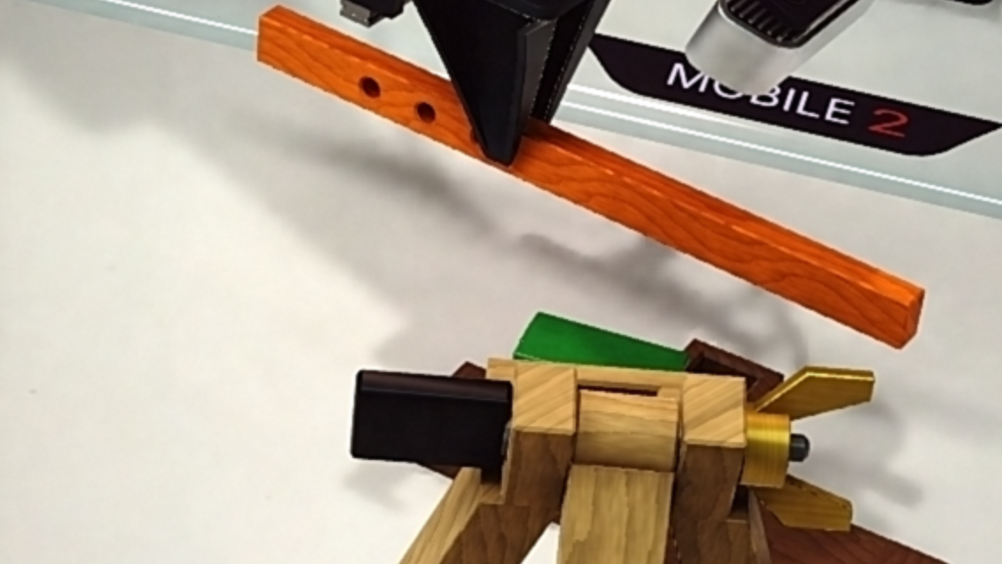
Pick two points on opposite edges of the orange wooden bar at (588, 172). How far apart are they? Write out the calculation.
Real size: about 1.8 cm
Opposite edges: (575, 204), (600, 146)
Apparent size = sqrt((600 - 575)^2 + (204 - 146)^2) = 63 px
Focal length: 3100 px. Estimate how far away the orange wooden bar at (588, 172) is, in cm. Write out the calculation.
Depth = focal length * real size / apparent size = 3100 * 1.8 / 63 = 88.6 cm
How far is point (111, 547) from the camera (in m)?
0.82
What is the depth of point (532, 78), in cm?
86.7
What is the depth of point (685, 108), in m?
1.03
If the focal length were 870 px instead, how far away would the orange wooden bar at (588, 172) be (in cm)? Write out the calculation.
Depth = focal length * real size / apparent size = 870 * 1.8 / 63 = 24.9 cm
